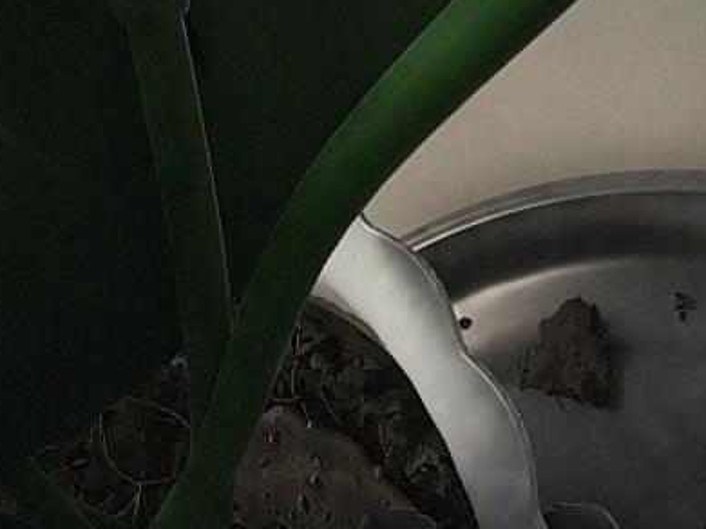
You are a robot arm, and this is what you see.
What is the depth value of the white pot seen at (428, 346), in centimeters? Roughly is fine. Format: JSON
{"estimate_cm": 9}
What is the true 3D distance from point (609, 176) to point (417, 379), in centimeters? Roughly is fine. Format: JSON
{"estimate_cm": 12}
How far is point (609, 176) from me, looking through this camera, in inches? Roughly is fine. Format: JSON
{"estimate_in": 8}
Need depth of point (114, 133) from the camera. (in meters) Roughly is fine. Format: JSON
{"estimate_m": 0.08}
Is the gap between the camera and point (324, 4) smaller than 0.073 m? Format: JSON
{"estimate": false}
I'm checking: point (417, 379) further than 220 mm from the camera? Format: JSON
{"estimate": false}
